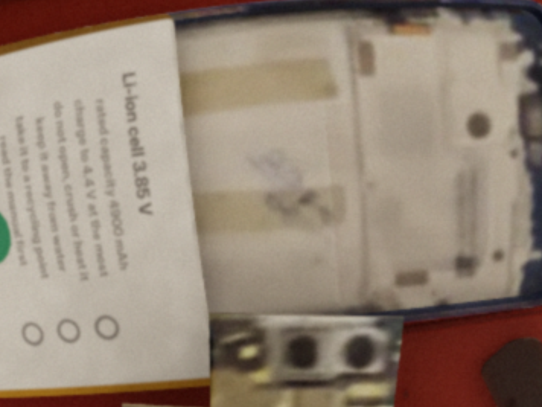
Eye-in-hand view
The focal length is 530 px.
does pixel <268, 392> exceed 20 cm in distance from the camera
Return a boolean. False
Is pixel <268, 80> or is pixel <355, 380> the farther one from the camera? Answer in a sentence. I think pixel <268, 80>.
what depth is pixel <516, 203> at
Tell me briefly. Roughly 12.0 cm from the viewpoint.
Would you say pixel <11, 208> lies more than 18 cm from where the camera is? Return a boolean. False
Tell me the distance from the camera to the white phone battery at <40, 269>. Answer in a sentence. Its depth is about 11.4 cm.
